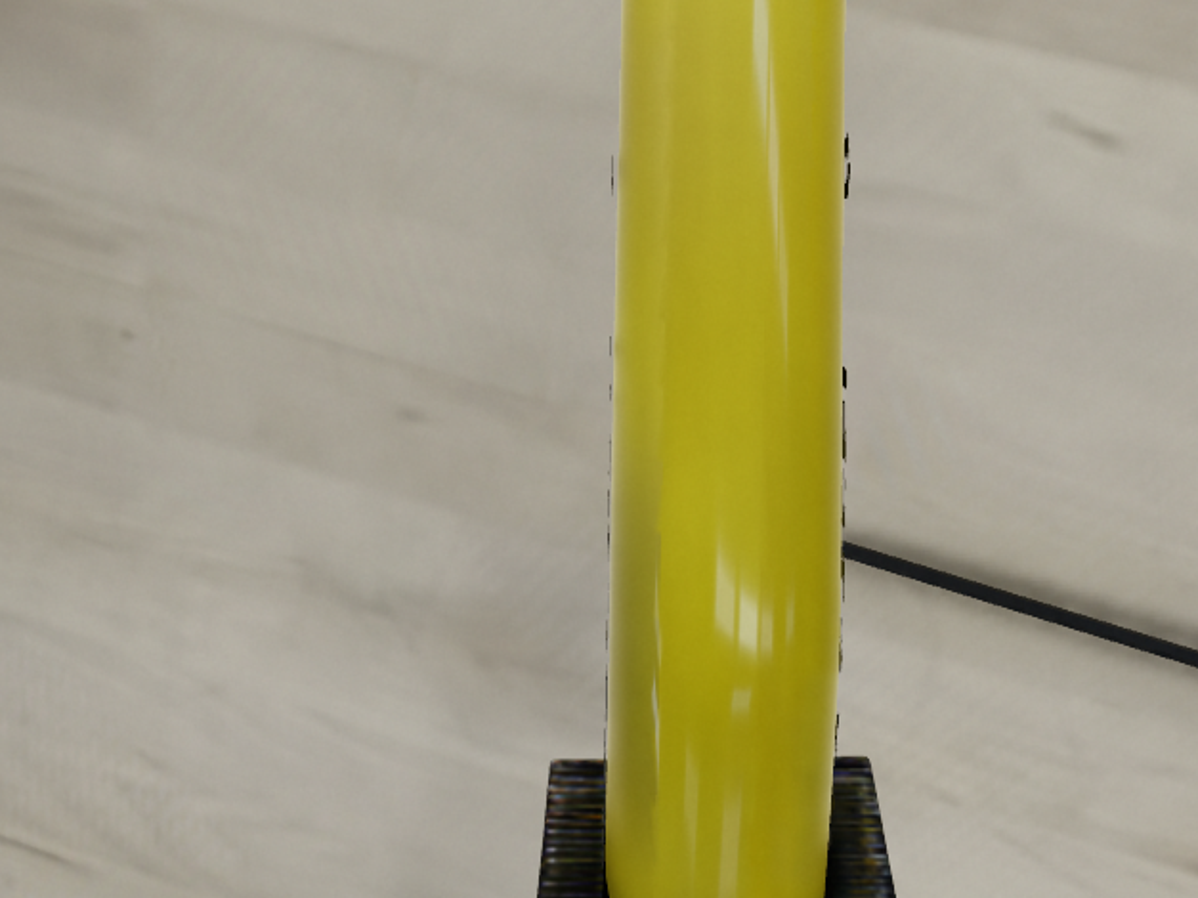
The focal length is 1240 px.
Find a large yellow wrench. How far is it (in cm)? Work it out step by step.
Position in the image: (723, 10)
Edges: (607, 542), (840, 545)
Span in pixels = sqrt((840 - 607)^2 + (545 - 542)^2) = 233 px
Physical span: about 1.8 cm
Depth = focal length * physical span / span in pixels = 1240 * 1.8 / 233 = 9.6 cm
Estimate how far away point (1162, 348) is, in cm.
32.4
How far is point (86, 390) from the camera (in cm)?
39.9
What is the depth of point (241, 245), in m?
0.375
